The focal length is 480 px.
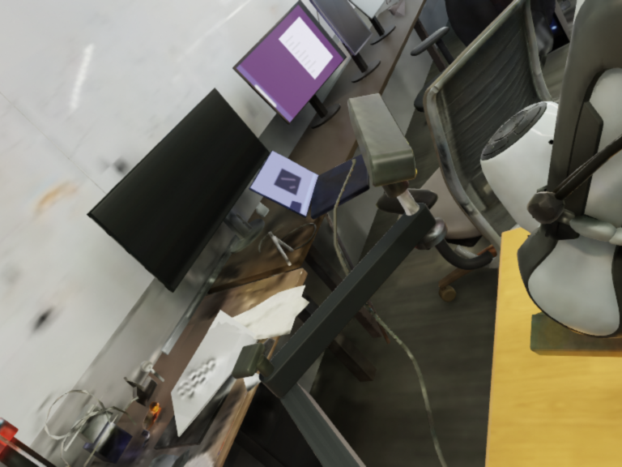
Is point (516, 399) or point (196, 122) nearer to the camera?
point (516, 399)

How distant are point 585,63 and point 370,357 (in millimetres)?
2031

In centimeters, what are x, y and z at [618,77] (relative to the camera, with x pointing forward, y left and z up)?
(22.4, -13.9, 7.1)

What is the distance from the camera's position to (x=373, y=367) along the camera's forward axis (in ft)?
6.77

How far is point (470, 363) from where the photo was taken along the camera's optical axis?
1.80m

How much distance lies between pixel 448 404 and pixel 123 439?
1.09 metres

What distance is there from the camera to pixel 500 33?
1.27 meters

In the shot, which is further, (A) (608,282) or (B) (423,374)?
(B) (423,374)

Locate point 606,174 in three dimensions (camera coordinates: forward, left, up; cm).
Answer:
(25.8, -15.4, 3.1)

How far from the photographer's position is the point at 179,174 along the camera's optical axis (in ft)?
5.81

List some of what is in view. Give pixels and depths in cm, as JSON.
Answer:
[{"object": "white sheet", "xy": [219, 347], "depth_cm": 135.4}]

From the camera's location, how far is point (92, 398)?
59.26 inches

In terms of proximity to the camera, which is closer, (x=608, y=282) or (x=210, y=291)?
(x=608, y=282)

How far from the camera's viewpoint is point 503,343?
2.776 feet

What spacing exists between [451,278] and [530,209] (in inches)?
71.71

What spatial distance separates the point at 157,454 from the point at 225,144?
120.7 centimetres

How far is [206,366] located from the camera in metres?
1.32

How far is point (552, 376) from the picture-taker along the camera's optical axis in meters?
0.75
